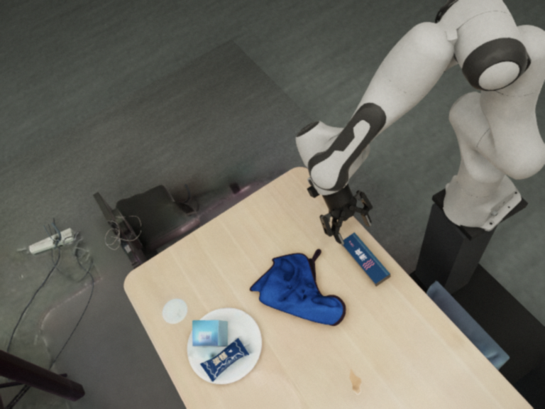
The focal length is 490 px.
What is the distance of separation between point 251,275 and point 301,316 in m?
0.204

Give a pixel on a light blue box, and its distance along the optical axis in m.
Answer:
[204, 338], 1.269 m

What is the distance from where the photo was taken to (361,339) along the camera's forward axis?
129.0 centimetres

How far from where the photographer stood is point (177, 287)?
4.748ft

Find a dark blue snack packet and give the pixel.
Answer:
(219, 365)

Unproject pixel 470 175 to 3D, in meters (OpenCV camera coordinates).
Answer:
(0.504, -0.075, 1.236)

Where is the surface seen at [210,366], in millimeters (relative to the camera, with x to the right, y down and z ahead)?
(-165, 428, 1289)

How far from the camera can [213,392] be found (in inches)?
50.08

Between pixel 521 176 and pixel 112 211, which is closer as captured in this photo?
pixel 521 176

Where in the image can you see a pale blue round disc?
[172,316]

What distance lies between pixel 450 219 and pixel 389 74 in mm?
637

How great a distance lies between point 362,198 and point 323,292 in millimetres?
291

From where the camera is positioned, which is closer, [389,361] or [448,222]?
[389,361]

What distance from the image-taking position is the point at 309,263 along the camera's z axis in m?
1.405

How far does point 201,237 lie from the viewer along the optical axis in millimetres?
1526

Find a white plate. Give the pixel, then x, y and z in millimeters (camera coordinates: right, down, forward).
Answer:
[239, 326], at (-92, 338, 1350)

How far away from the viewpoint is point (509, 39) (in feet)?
2.684

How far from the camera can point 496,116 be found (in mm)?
1030

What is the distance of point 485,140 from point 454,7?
344 mm

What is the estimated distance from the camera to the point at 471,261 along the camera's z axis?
163.7 cm

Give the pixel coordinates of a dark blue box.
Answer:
(378, 274)

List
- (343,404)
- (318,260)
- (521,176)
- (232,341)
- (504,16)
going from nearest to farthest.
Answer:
1. (504,16)
2. (521,176)
3. (343,404)
4. (232,341)
5. (318,260)
